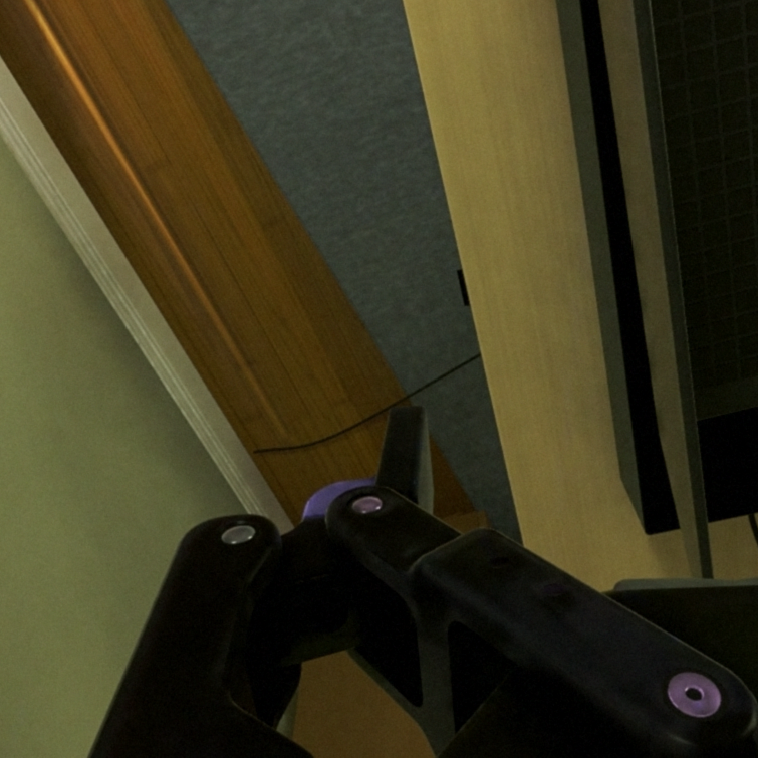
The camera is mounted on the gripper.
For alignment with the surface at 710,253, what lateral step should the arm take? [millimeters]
Taken left-right from the claw, the surface at 710,253 is located 139 millimeters right.
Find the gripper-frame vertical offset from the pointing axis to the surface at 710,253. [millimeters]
The up/down move of the end effector in its own frame that lines it up with the surface at 710,253 is 42 millimeters down.
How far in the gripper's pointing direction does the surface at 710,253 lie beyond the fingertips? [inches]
Along where the gripper points, the separation between its tips and the surface at 710,253 is 14.3 inches.
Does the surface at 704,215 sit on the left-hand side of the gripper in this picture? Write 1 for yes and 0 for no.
0
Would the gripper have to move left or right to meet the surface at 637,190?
To line up with the surface at 637,190, the gripper must shift right.
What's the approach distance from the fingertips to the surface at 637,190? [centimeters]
The approach depth from the fingertips to the surface at 637,190 is about 22.6 centimeters.
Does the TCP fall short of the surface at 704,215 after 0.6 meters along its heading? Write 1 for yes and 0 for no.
0
